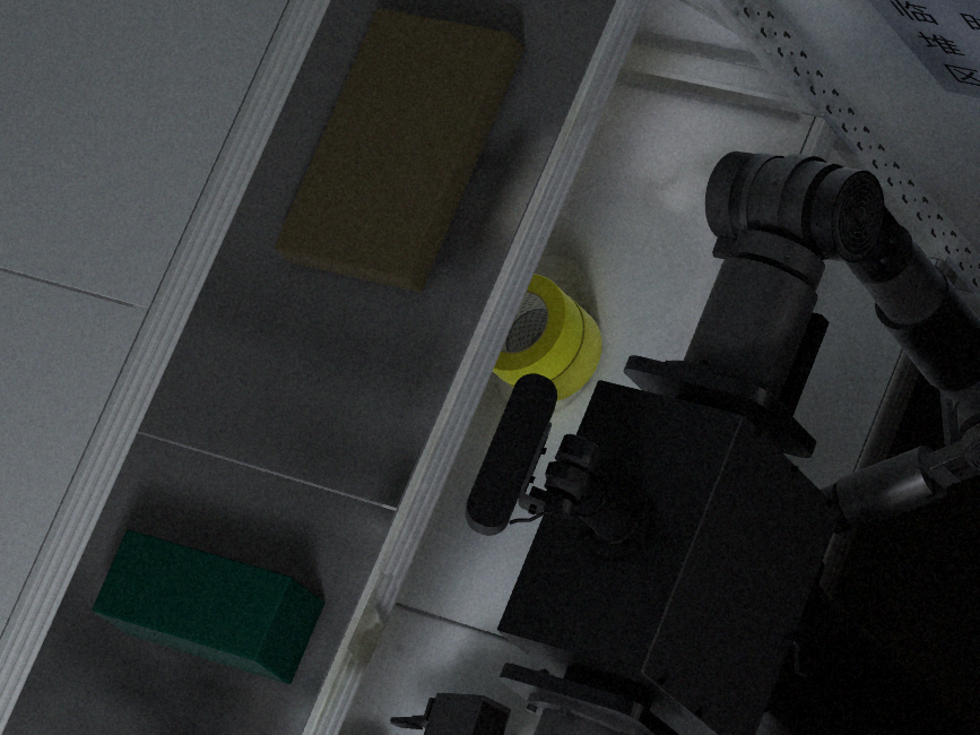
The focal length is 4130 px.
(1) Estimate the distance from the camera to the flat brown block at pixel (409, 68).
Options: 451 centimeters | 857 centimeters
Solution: 451 centimeters
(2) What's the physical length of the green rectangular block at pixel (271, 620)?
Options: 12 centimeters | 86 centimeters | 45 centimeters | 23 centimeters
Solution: 23 centimeters
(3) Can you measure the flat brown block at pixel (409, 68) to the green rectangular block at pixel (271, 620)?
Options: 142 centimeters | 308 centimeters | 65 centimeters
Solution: 65 centimeters
